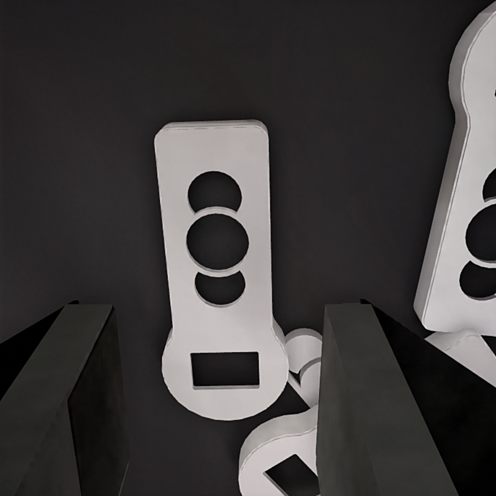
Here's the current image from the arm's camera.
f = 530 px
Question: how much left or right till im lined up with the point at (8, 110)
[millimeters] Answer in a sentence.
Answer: In the left-right direction, the point at (8, 110) is displaced from the claw by 37 mm to the left.

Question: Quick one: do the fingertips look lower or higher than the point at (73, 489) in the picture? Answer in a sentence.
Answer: In the picture, the fingertips appear higher than the point at (73, 489).

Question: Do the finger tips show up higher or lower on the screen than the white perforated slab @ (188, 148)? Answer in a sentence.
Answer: In the frame, the finger tips appear lower than the white perforated slab @ (188, 148).

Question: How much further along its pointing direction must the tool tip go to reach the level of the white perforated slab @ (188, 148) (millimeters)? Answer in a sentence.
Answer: Looking down the gripper's axis, the fingertips are behind the white perforated slab @ (188, 148) by 24 mm.

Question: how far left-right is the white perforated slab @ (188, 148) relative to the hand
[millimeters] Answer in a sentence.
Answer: Seen from the wrist camera, the white perforated slab @ (188, 148) is offset from the fingertips by 6 mm to the left.

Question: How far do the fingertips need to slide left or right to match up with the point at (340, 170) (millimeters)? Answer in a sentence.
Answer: Compared with the fingertips, the point at (340, 170) sits off to the side by 20 mm to the right.

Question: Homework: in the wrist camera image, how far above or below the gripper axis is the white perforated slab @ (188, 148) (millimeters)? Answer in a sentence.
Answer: Measured in the wrist cam image, the white perforated slab @ (188, 148)'s vertical distance from the end effector's aim line is 29 mm up.

